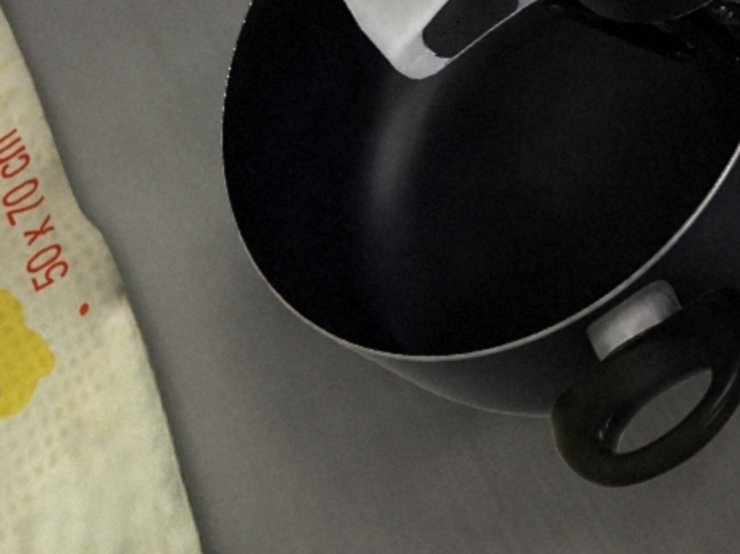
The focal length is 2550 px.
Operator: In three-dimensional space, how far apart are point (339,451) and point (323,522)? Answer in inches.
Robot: The distance separating point (339,451) and point (323,522) is roughly 1.3 inches.
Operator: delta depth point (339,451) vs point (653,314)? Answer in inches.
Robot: Point (339,451) is more remote from the camera than point (653,314) by 9.5 inches.
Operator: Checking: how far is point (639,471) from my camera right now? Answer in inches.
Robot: From the lens, point (639,471) is about 32.9 inches away.
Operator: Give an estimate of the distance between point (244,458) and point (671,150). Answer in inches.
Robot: From point (244,458) to point (671,150) it is 10.0 inches.
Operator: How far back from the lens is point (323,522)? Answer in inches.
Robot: From the viewpoint of this photo, point (323,522) is 43.4 inches away.
